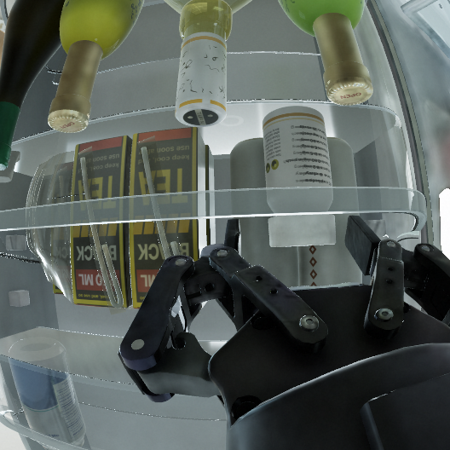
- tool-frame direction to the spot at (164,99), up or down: Up.
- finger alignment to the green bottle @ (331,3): Right: 3 centimetres, up: 15 centimetres.
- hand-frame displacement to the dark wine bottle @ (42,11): Left: 20 centimetres, up: 19 centimetres, forward: 5 centimetres.
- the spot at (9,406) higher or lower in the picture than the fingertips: Lower.
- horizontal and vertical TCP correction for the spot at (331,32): Right: 2 centimetres, up: 13 centimetres.
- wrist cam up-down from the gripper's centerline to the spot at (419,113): Up: 8 centimetres.
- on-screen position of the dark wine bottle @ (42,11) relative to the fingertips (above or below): Above.
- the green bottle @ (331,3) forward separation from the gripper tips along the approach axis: 2 centimetres.
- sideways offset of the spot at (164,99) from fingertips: Left: 12 centimetres.
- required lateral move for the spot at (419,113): Right.
